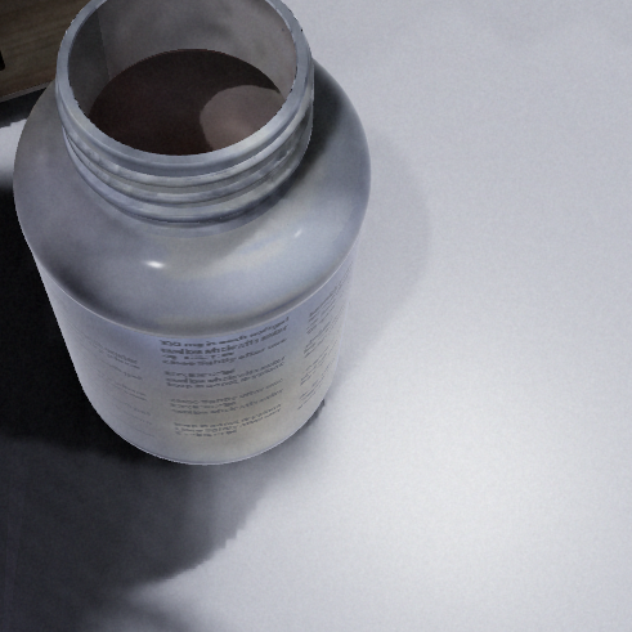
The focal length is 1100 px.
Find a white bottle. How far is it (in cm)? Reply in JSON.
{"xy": [164, 89], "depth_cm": 19.9}
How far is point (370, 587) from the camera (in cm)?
20.8
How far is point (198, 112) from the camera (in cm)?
20.6
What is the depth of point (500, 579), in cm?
20.8
